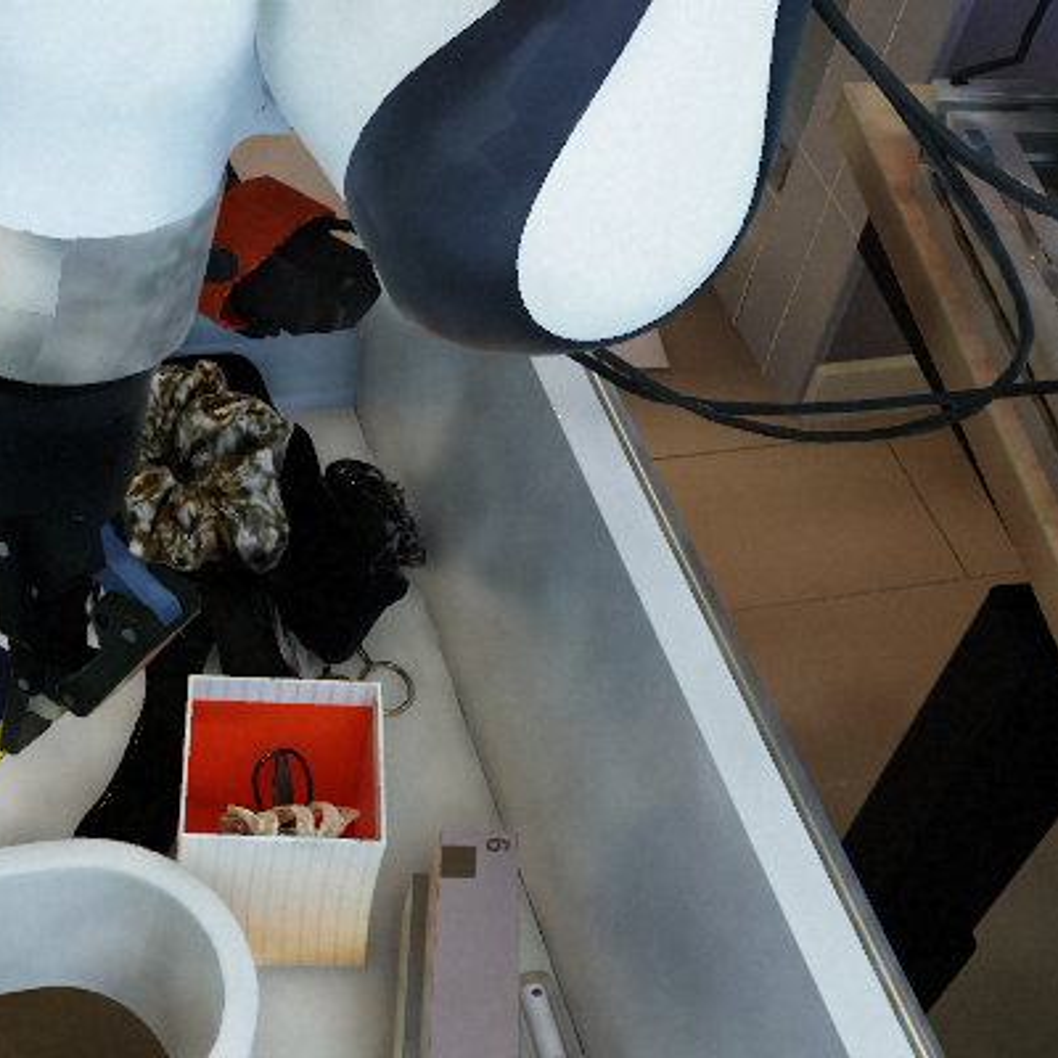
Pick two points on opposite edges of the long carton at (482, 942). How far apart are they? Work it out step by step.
Physical span ≈ 3.3 cm
Edges: (425, 942), (518, 942)
Span in pixels = 518 − 425 = 93 px
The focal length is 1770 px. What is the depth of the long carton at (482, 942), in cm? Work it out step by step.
Distance from the camera = focal length × physical span / span in pixels = 1770 × 3.3 / 93 = 62.8 cm
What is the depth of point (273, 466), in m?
0.776
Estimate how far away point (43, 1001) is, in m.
1.332
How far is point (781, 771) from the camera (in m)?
0.582
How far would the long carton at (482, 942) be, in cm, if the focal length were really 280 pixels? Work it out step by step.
Distance from the camera = focal length × physical span / span in pixels = 280 × 3.3 / 93 = 9.9 cm
